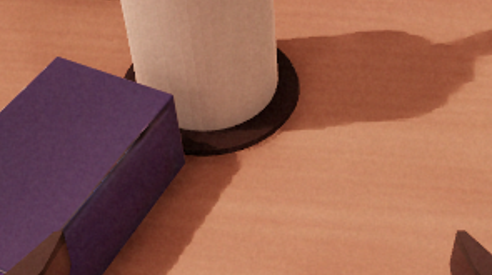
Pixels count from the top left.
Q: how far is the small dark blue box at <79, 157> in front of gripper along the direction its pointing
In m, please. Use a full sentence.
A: The gripper's remaining advance to be level with the small dark blue box at <79, 157> is 0.11 m.
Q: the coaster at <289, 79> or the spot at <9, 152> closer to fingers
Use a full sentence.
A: Looking at the coaster at <289, 79> and the spot at <9, 152>, the one closer to the robot's fingers is the spot at <9, 152>.
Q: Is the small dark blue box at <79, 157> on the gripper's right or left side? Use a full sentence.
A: Compared with the jaws, the small dark blue box at <79, 157> is off to the left.
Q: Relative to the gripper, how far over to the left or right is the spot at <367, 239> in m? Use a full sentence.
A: Seen from the wrist camera, the spot at <367, 239> is offset from the fingertips by 0.04 m right.
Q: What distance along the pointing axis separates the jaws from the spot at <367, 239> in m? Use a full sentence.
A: The fingertips would draw level with the spot at <367, 239> after a forward move of 0.11 m.
